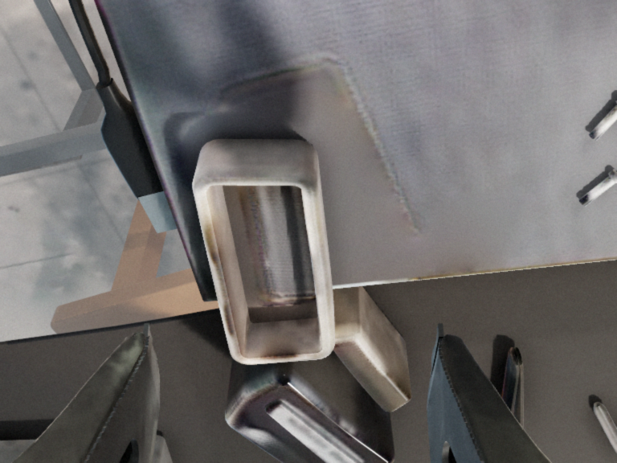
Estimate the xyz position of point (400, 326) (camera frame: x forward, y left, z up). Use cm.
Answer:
(24.1, -3.0, -3.1)

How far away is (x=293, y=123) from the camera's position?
162mm

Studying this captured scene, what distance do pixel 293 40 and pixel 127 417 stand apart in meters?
0.080

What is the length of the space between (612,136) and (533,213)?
0.085 ft

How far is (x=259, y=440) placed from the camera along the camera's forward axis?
0.226m

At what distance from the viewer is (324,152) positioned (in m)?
0.166

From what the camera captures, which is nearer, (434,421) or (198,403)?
(434,421)

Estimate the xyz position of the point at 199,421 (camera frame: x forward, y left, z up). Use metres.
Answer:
(0.276, 0.041, -0.072)

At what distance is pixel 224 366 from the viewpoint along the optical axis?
0.255 metres

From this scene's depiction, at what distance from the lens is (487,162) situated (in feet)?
0.550

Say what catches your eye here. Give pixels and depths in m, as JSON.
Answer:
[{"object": "small screw", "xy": [610, 118], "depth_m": 0.157}]

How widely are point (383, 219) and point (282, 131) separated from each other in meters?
0.035

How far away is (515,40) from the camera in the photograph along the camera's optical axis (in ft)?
0.487

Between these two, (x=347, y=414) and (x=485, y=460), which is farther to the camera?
(x=347, y=414)

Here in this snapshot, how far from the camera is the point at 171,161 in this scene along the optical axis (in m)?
0.169

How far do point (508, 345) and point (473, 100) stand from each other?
116mm

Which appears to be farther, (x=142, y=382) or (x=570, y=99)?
(x=570, y=99)

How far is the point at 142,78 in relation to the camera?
15.5 centimetres
